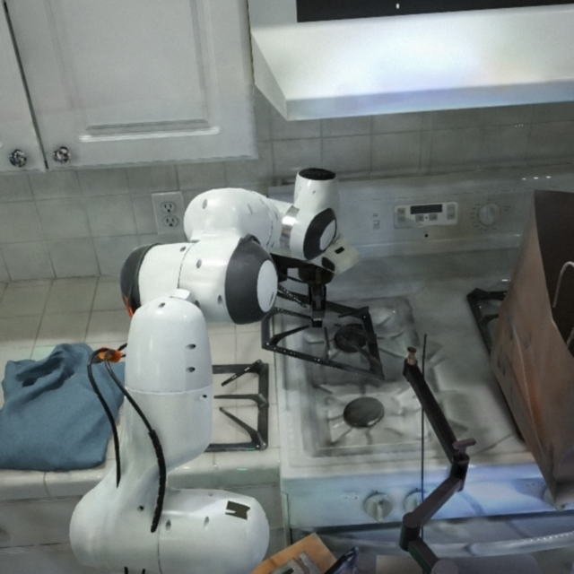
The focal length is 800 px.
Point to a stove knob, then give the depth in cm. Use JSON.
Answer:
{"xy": [374, 508], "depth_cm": 146.6}

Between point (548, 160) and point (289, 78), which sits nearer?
point (289, 78)

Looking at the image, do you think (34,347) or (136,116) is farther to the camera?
(34,347)

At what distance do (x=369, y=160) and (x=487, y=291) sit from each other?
1.310 ft

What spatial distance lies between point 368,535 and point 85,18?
1.063 meters

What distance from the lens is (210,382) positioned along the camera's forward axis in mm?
1009

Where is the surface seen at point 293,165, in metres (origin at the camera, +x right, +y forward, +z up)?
(0.015, 1.808, 0.274)

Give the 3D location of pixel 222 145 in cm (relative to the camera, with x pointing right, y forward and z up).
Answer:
(-11.4, 142.8, 25.2)

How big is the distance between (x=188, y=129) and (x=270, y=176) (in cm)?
43.4

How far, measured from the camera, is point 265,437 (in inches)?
59.82

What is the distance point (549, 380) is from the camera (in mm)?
1274

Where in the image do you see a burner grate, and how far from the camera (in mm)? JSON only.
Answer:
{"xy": [262, 417], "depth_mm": 1560}

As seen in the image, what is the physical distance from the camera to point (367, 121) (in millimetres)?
1751

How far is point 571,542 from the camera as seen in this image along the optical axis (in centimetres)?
151.0

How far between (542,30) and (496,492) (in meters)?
0.813

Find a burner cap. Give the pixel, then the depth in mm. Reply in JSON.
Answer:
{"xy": [369, 407], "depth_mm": 1586}

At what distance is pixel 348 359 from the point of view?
5.667 feet

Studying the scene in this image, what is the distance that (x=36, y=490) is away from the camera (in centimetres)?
148.6

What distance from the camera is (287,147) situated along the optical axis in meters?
1.779

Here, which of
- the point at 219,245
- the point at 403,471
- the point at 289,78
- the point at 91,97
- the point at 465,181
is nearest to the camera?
the point at 219,245
